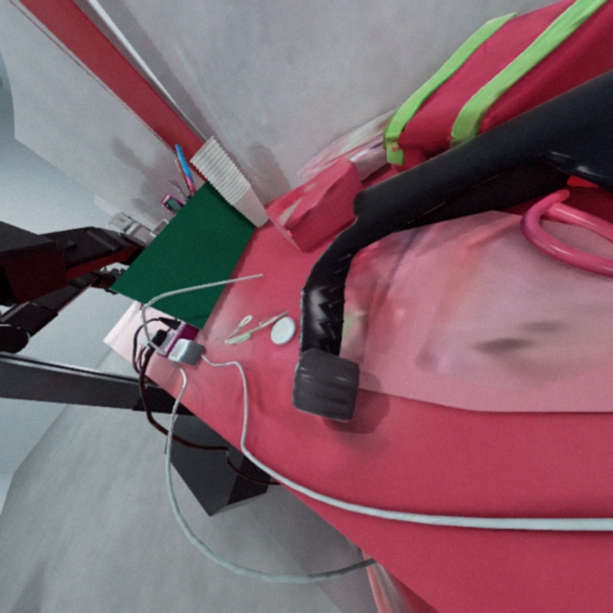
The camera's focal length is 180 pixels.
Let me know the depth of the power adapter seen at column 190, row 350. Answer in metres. 0.316 metres
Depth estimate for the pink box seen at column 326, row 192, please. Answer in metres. 0.263 metres
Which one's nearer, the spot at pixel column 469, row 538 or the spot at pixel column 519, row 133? The spot at pixel column 469, row 538
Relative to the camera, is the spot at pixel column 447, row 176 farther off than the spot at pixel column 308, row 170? Nope
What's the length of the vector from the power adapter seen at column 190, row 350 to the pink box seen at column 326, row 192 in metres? 0.342 metres
